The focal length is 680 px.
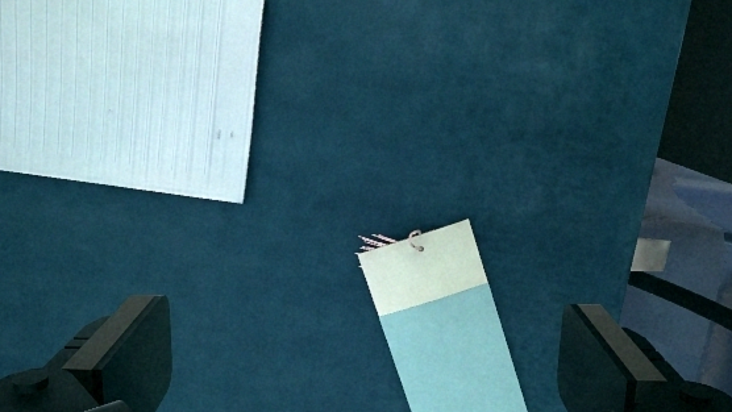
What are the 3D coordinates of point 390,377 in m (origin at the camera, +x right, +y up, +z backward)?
(0.015, -0.107, -0.424)

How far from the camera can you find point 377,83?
15.12 inches

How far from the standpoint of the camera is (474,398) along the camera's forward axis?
42.4 cm

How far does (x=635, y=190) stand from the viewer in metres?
0.399

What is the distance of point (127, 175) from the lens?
38.9cm

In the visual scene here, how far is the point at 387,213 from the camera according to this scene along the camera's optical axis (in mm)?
401

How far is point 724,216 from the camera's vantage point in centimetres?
65.5

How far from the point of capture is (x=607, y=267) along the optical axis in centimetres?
41.0

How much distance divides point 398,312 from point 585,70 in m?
0.178

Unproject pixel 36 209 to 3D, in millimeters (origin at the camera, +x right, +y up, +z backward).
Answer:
(-192, -2, -399)

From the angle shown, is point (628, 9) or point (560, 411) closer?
point (628, 9)

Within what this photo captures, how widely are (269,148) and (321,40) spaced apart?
0.068 metres

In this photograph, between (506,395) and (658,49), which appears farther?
(506,395)

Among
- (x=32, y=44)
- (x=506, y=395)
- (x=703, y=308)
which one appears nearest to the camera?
(x=32, y=44)

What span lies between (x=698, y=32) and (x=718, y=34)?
0.029 meters

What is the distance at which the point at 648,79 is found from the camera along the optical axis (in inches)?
15.14

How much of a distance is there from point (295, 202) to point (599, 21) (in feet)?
0.656

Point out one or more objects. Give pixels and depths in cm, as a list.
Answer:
- green cream strip (441, 387): 42.2 cm
